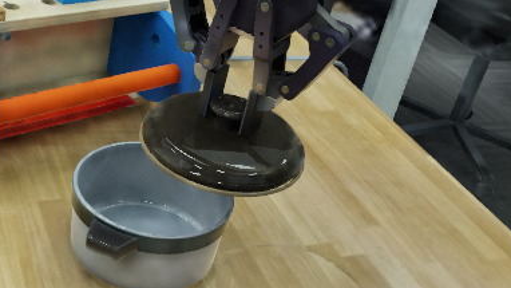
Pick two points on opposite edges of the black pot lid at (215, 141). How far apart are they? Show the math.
Real size ≈ 12.1 cm
Edge pixels: (141, 123), (304, 164)
Size in the image = √((304 - 141)² + (164 - 123)²) = 168 px
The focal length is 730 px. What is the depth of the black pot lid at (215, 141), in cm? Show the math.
Distance from the camera = focal length × real size / size in the image = 730 × 12.1 / 168 = 52.6 cm
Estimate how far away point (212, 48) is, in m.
0.503
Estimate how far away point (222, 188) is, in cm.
49.2
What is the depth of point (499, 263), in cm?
67.1
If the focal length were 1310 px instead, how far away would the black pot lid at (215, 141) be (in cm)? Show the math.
Distance from the camera = focal length × real size / size in the image = 1310 × 12.1 / 168 = 94.4 cm
